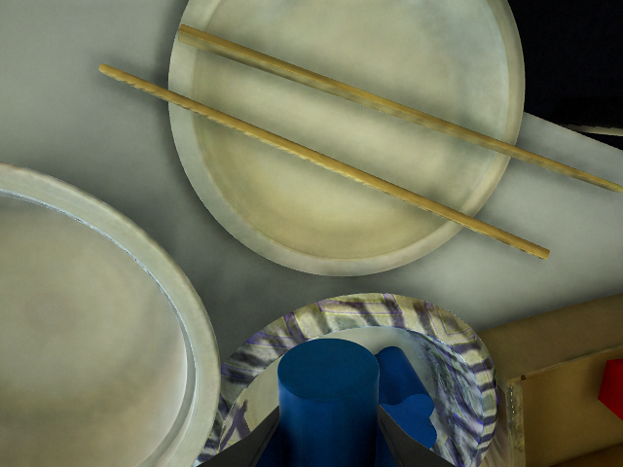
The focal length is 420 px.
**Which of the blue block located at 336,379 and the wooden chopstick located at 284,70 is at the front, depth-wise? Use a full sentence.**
Between the blue block located at 336,379 and the wooden chopstick located at 284,70, the lens is nearest to the blue block.

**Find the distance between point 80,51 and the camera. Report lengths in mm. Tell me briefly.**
Looking through the camera, point 80,51 is about 173 mm away.

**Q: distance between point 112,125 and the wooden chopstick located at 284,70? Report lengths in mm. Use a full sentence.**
Point 112,125 and the wooden chopstick located at 284,70 are 78 mm apart.

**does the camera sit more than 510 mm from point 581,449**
No.

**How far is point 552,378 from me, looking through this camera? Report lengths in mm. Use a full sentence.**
The distance between the camera and point 552,378 comes out to 250 mm.

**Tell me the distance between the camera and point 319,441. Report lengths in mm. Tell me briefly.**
In camera coordinates, point 319,441 has a depth of 112 mm.

